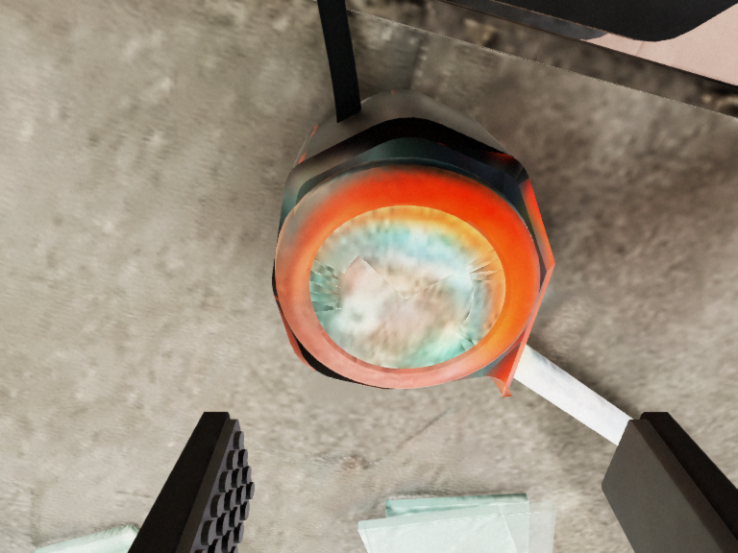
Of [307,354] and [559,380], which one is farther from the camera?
[559,380]

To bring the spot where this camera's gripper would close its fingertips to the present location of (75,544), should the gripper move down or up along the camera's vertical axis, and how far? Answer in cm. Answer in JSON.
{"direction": "down", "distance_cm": 9.3}

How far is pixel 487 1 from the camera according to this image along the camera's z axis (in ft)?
1.60

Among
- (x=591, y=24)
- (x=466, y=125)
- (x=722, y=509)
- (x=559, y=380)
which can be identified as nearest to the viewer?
(x=722, y=509)

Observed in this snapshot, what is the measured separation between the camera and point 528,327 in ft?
0.30

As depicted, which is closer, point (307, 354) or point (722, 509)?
point (722, 509)

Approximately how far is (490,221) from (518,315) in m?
0.02

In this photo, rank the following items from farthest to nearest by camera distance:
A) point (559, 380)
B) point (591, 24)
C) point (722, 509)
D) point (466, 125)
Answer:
point (591, 24) → point (559, 380) → point (466, 125) → point (722, 509)

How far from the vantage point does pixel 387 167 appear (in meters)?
0.07

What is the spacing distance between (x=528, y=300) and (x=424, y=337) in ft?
0.07

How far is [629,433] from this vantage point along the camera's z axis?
0.249 ft

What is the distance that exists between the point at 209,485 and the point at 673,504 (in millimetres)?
72

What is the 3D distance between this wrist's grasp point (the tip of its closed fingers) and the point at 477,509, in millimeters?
113

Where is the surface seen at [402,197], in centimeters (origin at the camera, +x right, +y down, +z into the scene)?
(0.6, -1.3, 7.1)

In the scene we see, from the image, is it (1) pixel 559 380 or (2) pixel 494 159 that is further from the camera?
(1) pixel 559 380

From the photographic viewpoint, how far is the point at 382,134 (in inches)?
2.80

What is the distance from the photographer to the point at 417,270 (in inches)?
3.10

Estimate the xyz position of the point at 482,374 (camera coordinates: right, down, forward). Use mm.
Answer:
(27, 23, 98)

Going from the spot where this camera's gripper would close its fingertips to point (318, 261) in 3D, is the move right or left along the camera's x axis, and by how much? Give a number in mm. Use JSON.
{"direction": "left", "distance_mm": 22}

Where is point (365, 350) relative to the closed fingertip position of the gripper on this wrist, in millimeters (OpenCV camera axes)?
(-13, -13, -1)

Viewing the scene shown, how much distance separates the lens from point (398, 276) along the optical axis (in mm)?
80

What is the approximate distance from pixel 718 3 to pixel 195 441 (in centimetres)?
53.1

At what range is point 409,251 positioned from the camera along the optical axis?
0.251ft

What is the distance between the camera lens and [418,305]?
0.272 feet

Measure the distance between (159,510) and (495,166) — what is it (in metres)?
0.07

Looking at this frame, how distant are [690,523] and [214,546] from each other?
0.231ft

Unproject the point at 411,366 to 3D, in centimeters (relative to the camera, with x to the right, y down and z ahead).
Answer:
(0.9, 2.0, 9.2)
